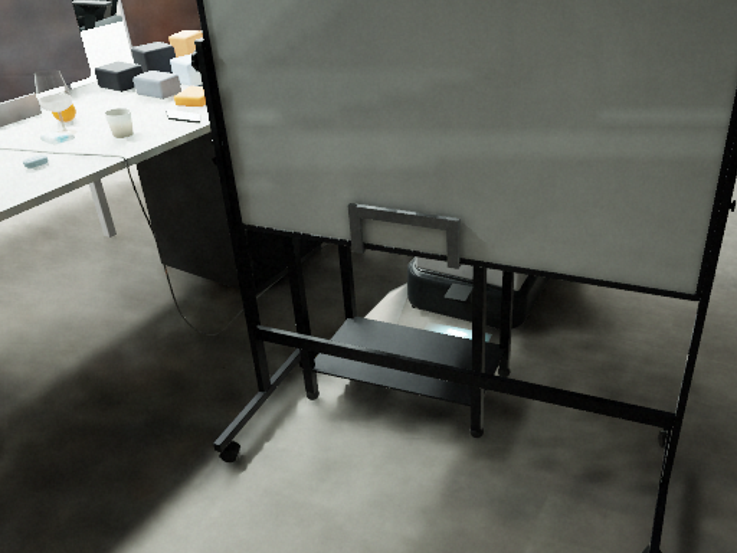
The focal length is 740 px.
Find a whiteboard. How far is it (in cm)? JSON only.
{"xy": [605, 91], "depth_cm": 150.6}
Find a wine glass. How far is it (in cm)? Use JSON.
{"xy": [48, 91], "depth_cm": 219.4}
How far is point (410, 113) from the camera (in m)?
1.67
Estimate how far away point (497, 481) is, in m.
2.12
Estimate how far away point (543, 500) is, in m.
2.06
